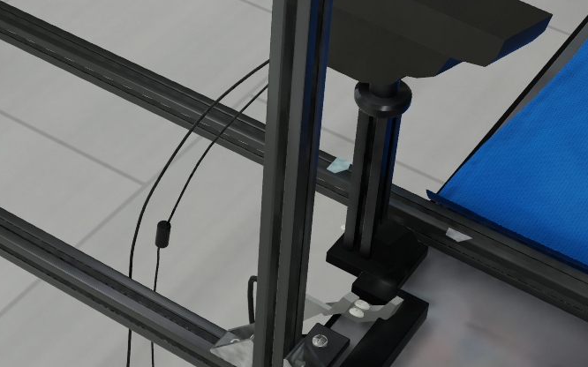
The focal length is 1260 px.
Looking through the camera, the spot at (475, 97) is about 2.1 m away.
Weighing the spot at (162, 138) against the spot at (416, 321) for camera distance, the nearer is the spot at (416, 321).
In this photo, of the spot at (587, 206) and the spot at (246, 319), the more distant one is the spot at (246, 319).
